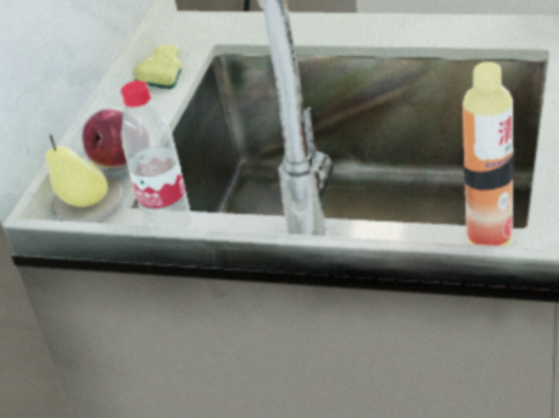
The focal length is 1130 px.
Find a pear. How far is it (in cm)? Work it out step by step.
Pixel: (69, 173)
Edges: (44, 158), (101, 199)
Size in the image = √((101 − 44)² + (199 − 158)²) = 70 px
True size ≈ 8.5 cm
Depth = focal length × true size ÷ size in the image = 1130 × 8.5 ÷ 70 = 137.2 cm
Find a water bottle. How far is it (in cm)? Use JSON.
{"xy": [151, 178], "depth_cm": 129.0}
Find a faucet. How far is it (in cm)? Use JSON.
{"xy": [309, 183], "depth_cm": 124.9}
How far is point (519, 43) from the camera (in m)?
1.610
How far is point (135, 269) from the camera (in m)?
1.334
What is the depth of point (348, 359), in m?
1.355
